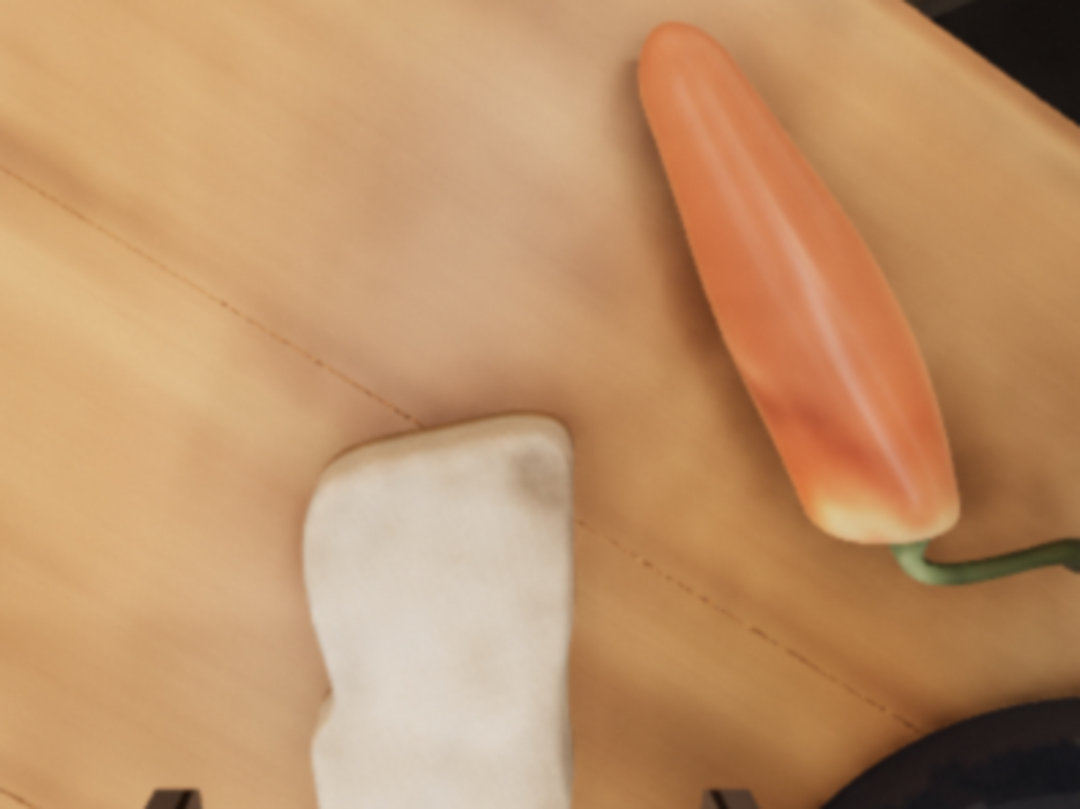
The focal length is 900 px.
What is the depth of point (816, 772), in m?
0.254
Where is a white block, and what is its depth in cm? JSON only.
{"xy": [460, 758], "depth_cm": 22.5}
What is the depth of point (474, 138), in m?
0.223
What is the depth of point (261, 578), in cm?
24.2
